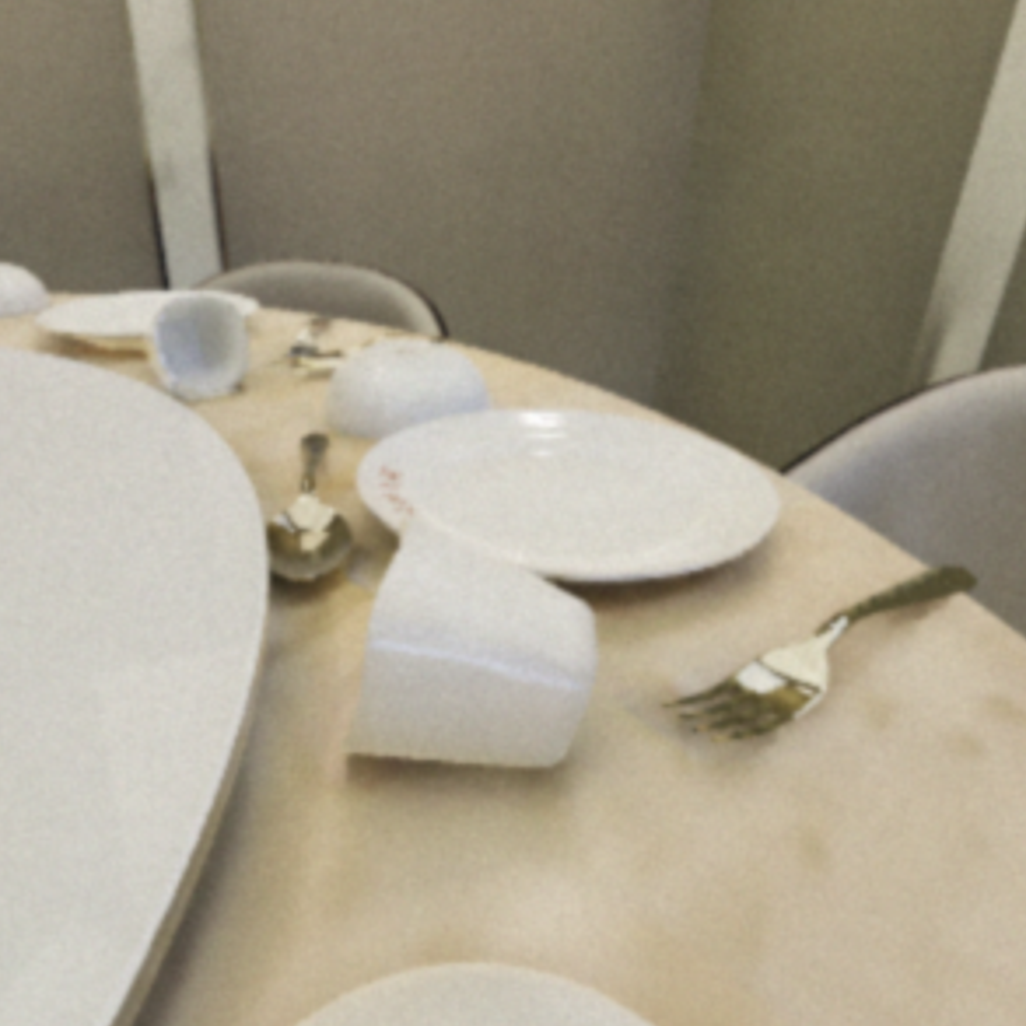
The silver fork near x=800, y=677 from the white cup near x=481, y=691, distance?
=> 0.130 metres
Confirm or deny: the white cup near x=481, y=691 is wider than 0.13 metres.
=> No
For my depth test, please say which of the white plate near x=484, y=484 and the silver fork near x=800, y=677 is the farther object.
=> The white plate
